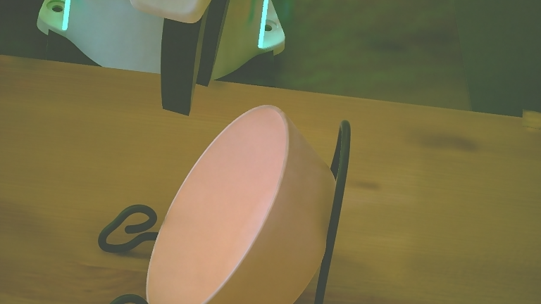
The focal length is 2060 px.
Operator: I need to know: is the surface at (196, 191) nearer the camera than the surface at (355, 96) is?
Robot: Yes.
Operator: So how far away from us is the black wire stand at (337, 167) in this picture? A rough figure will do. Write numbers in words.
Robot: Four feet.
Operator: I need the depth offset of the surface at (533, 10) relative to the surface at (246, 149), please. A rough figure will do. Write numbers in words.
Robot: Three feet.
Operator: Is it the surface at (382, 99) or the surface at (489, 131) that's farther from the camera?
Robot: The surface at (382, 99).
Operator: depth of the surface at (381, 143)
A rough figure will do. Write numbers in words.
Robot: Four feet.
